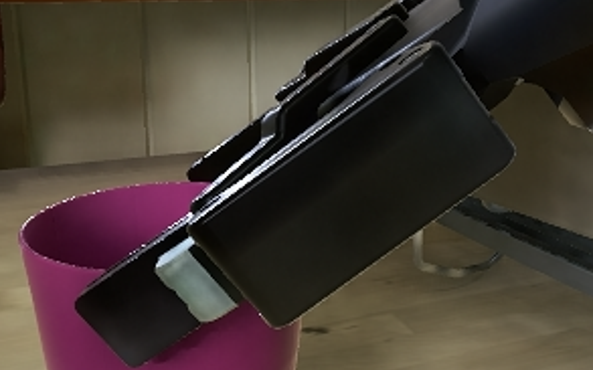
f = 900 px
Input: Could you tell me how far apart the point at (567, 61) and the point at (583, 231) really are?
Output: 14.0 cm.
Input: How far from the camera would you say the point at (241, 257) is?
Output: 17.0 cm.
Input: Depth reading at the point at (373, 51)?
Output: 20.7 cm.
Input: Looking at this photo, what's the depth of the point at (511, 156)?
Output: 16.3 cm.
